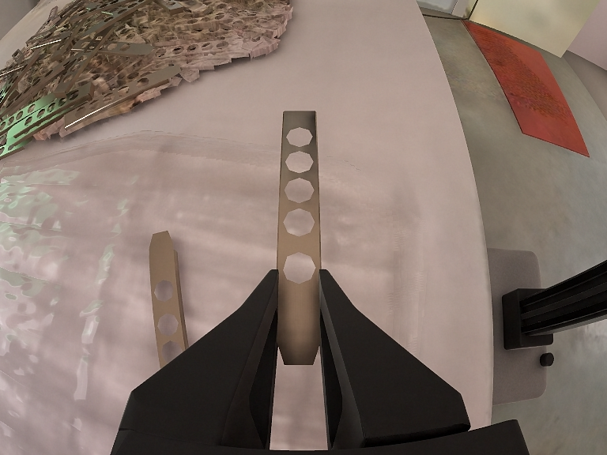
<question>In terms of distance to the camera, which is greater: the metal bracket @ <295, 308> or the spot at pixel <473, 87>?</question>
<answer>the spot at pixel <473, 87></answer>
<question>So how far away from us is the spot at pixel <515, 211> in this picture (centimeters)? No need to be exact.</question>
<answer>approximately 107 centimeters</answer>
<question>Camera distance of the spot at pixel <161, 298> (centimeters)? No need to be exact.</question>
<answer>approximately 16 centimeters</answer>
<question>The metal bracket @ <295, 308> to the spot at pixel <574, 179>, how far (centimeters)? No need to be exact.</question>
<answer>approximately 175 centimeters</answer>
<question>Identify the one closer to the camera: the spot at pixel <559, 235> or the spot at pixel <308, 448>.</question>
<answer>the spot at pixel <308, 448></answer>
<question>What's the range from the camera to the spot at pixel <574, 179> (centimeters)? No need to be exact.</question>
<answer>approximately 116 centimeters</answer>
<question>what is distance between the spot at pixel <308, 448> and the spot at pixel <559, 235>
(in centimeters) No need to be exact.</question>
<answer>approximately 143 centimeters</answer>
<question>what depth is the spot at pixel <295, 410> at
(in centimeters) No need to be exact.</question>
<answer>approximately 14 centimeters</answer>
